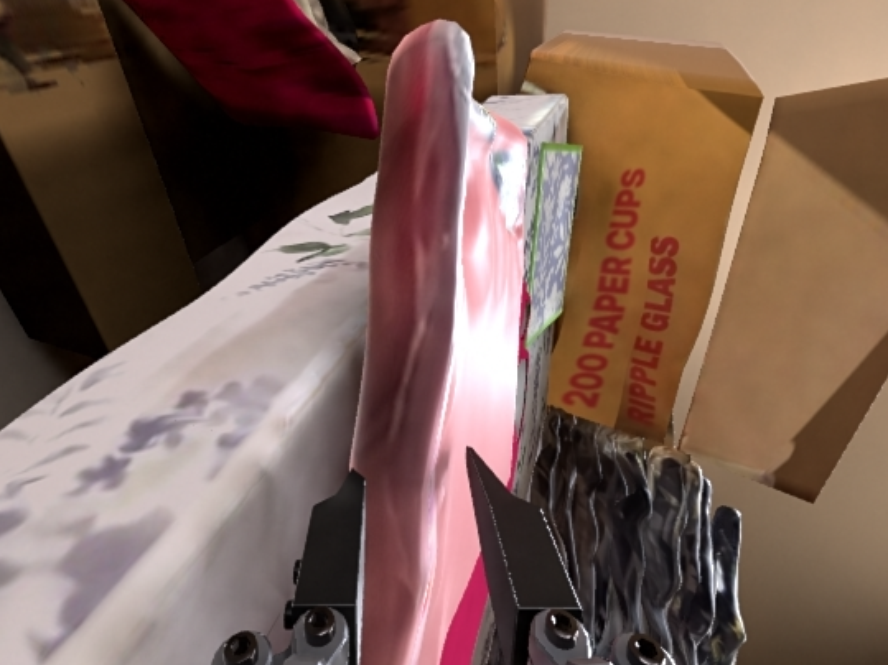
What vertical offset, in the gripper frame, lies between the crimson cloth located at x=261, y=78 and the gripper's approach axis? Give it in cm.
up 15.1
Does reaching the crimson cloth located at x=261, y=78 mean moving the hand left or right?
left
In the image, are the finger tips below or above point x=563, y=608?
above
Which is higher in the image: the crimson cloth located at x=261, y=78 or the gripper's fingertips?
the crimson cloth located at x=261, y=78
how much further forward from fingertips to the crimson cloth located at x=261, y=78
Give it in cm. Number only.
39.3
